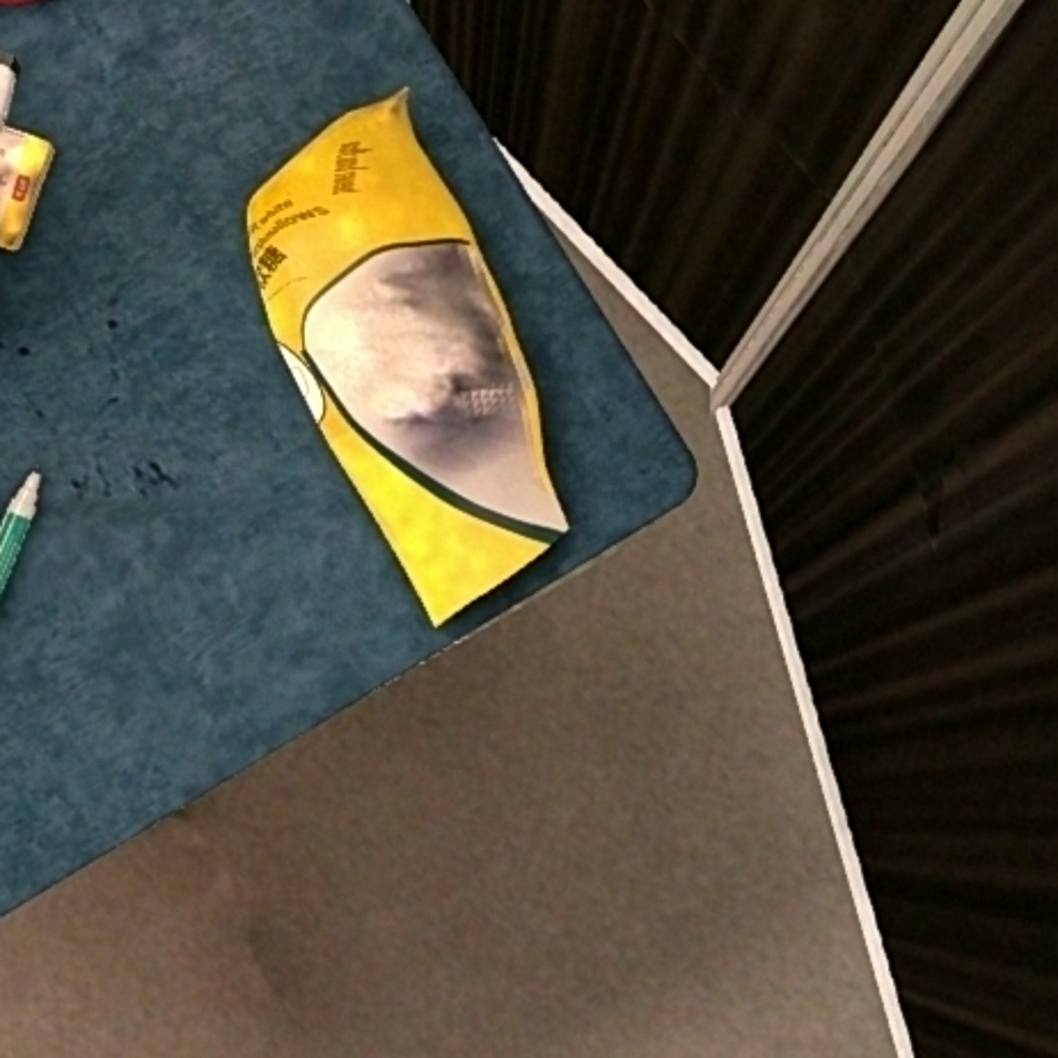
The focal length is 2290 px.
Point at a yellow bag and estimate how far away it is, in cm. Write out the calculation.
Location: (411, 420)
Edges: (309, 142), (506, 576)
Apparent size = √((506 − 309)² + (576 − 142)²) = 477 px
True size ≈ 30.6 cm
Distance = focal length × true size ÷ apparent size = 2290 × 30.6 ÷ 477 = 146.9 cm
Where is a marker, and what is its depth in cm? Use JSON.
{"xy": [17, 507], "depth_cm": 150.0}
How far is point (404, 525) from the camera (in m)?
1.448
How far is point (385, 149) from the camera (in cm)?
148.0
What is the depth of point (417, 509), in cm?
144.3
